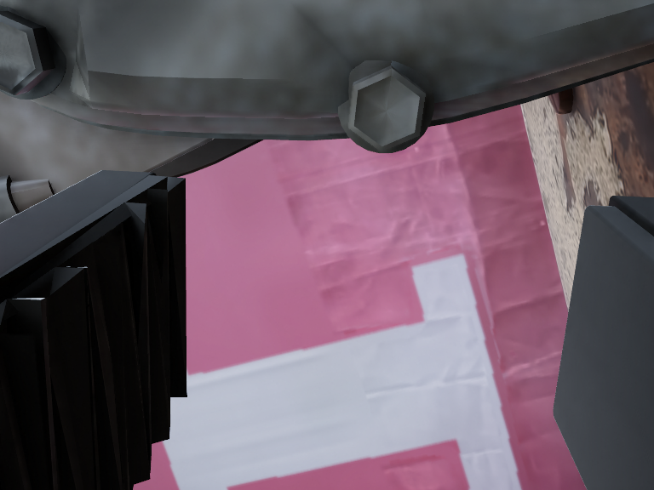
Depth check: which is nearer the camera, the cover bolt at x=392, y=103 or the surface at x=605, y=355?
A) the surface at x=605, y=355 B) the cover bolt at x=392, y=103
A
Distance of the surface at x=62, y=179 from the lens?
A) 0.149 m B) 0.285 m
A
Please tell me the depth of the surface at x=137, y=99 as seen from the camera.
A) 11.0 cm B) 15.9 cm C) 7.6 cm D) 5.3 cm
A
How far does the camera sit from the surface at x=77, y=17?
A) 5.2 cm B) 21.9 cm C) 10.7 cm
C
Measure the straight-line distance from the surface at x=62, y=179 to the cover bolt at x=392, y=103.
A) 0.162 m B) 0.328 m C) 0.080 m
C
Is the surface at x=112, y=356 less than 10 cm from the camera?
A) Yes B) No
A
